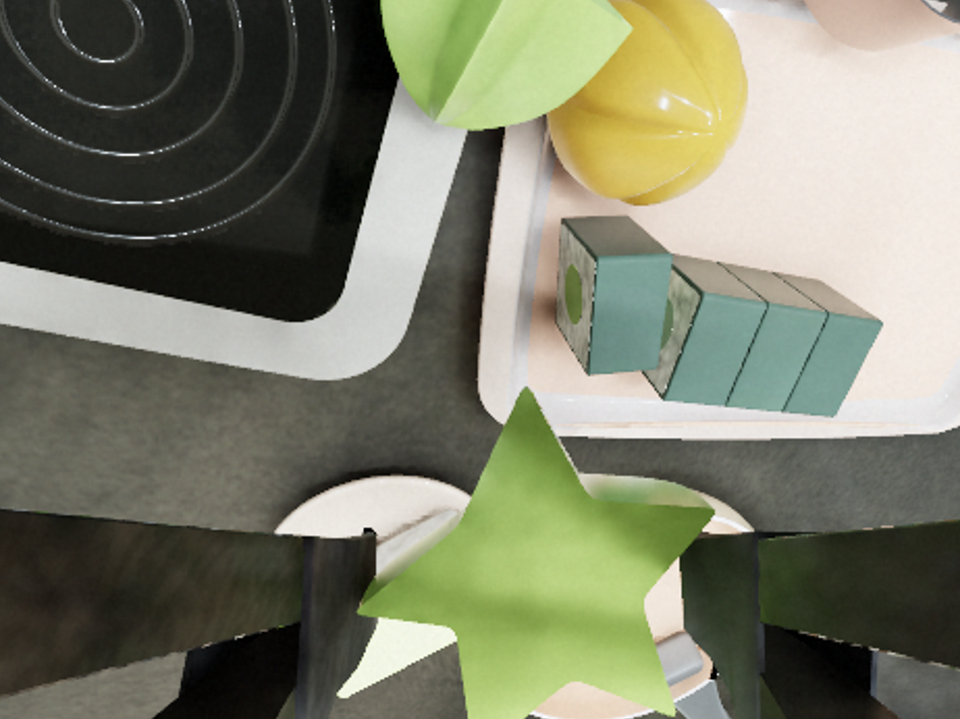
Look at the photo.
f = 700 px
Which way is the green sushi slice at 828,383 from the fingertips, left or right, and how far in inches? Round it. Write numbers in words. -> four inches to the right
Forward distance along the gripper's axis, fingertips to the green sushi slice at 828,383 in inches? Round it. Write numbers in words. -> five inches
